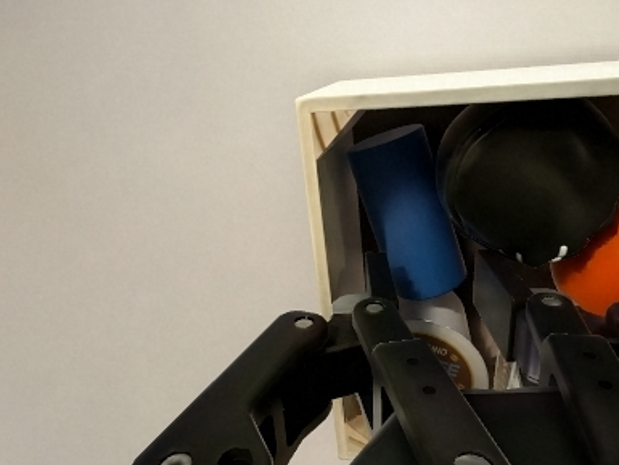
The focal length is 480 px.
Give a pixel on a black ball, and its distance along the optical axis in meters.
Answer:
(547, 187), 0.129 meters

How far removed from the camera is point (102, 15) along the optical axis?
0.20 m

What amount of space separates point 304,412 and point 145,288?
0.16 metres

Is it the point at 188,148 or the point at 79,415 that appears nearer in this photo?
the point at 188,148

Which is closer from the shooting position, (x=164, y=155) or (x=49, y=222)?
(x=164, y=155)

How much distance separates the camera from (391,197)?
16.5 centimetres

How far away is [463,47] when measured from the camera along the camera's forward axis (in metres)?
0.17

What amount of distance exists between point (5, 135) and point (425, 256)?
20.8 cm

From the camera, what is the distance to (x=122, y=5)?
0.20m

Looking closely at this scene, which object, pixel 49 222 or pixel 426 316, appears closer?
pixel 426 316

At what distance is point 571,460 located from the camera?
0.254 ft

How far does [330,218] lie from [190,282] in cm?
11.6

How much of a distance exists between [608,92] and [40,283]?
277mm

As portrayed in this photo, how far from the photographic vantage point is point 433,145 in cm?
18.4

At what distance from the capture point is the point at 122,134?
0.734 ft

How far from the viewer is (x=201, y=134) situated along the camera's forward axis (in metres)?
0.21

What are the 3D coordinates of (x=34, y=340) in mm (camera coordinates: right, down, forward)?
(-159, 63, 291)

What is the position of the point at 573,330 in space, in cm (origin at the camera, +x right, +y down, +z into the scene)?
(6.1, 2.3, 10.8)
